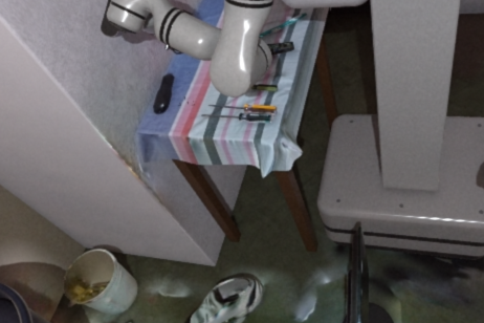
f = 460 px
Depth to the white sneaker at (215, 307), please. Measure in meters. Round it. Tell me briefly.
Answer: It's 1.4 m away.
